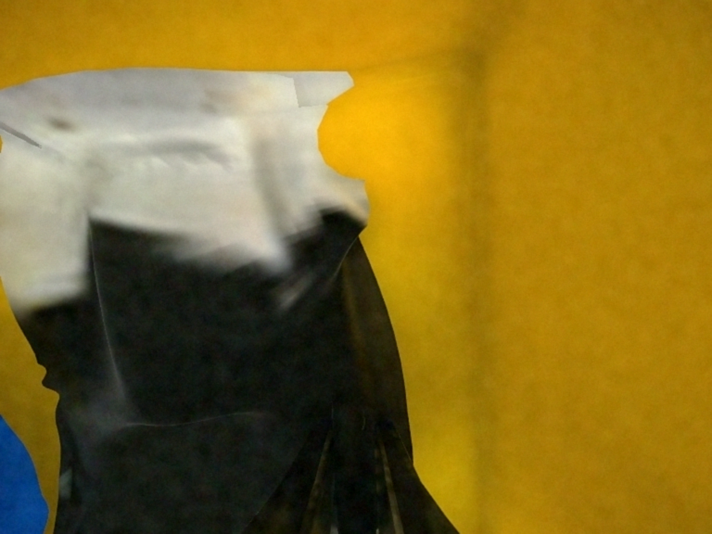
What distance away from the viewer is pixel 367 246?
0.082 m

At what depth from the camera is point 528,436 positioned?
0.062 meters

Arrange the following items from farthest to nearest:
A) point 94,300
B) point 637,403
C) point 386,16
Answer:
point 94,300 → point 386,16 → point 637,403

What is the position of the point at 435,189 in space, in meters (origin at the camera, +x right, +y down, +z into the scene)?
(0.026, -0.025, 0.077)

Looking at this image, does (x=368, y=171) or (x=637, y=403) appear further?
(x=368, y=171)

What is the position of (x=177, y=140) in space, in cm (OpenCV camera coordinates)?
(-5.9, -4.2, 7.9)

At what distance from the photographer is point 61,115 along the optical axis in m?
0.074

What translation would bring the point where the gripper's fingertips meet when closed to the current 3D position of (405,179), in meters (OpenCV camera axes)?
(0.016, -0.088, 0.007)

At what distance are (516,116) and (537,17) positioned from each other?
0.055ft

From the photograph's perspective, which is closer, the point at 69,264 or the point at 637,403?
the point at 637,403

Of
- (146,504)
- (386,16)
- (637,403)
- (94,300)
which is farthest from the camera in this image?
(146,504)

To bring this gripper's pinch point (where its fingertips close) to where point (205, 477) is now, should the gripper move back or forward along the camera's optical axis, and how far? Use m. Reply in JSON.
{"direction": "forward", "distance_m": 0.030}

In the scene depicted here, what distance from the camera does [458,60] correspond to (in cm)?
6.9

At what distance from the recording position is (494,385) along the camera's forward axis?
0.077 meters

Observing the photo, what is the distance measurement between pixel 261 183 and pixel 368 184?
0.115 feet

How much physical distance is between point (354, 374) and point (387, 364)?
0.45 inches

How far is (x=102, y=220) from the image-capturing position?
0.235ft

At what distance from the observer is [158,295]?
0.056 m

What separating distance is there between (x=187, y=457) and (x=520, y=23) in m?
0.175

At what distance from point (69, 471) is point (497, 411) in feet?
0.532

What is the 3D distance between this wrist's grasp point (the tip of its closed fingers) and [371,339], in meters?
0.037

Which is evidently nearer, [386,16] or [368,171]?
[386,16]

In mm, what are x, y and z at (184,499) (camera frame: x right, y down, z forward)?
(-75, 102, 105)

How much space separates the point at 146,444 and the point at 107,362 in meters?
0.044

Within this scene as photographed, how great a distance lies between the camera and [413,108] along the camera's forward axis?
0.075 m

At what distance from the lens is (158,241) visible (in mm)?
64

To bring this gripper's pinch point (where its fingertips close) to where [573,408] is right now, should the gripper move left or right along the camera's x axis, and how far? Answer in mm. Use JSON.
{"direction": "right", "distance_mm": 43}
